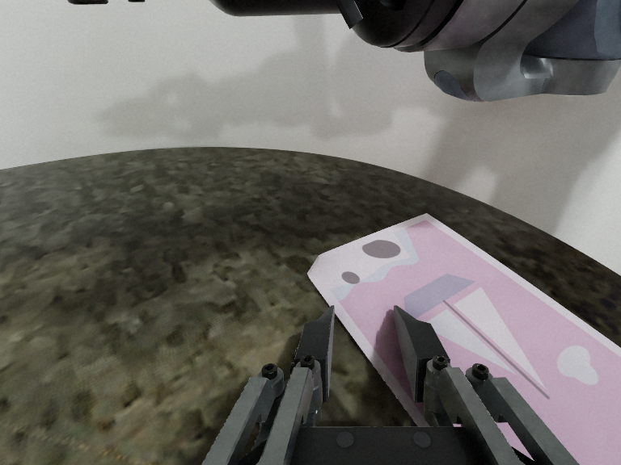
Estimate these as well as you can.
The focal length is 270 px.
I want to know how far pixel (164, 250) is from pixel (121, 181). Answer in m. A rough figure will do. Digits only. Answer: 0.14
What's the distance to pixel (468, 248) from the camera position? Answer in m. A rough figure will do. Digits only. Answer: 0.20
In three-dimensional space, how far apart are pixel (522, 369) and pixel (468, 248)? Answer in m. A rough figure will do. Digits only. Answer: 0.09
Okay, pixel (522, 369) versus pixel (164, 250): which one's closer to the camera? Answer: pixel (522, 369)
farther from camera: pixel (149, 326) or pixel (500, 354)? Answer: pixel (149, 326)
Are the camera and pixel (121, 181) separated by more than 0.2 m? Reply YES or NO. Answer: YES
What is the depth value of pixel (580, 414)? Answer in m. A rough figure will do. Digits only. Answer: 0.11
